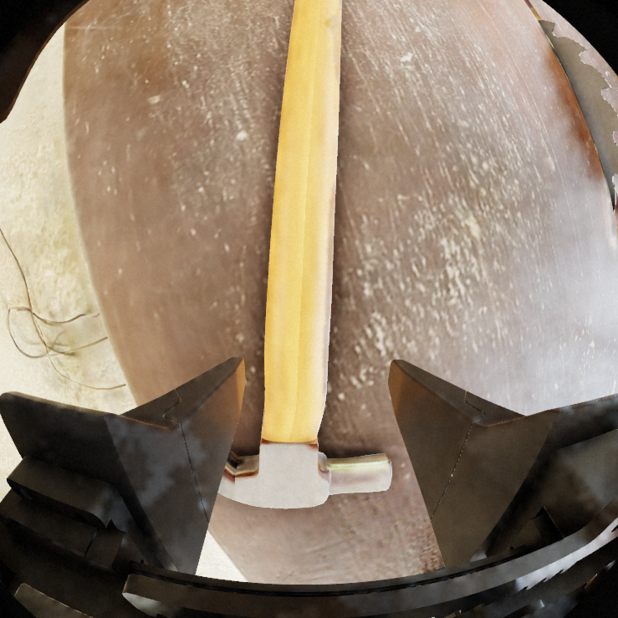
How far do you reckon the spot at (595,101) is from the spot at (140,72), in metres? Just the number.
0.349
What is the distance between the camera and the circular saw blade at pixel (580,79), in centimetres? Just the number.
14.6
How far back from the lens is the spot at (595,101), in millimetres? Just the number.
144
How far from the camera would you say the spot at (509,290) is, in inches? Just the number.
6.9
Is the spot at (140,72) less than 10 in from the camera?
yes
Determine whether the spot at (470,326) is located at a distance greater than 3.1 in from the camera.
yes
